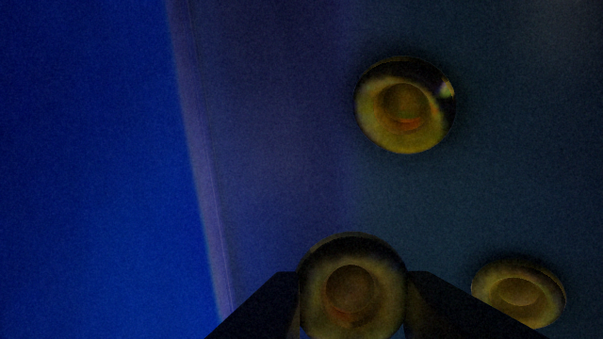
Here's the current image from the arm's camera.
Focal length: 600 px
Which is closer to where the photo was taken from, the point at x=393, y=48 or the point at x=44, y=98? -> the point at x=44, y=98
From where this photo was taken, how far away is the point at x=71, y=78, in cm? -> around 10.9 centimeters
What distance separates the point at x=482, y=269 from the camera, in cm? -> around 14.6 centimeters
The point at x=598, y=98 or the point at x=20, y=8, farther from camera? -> the point at x=598, y=98
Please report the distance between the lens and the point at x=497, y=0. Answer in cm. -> around 11.4 centimeters
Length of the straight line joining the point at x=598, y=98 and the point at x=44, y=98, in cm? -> around 10.3 centimeters
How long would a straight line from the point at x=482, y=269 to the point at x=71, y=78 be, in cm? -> around 10.2 centimeters
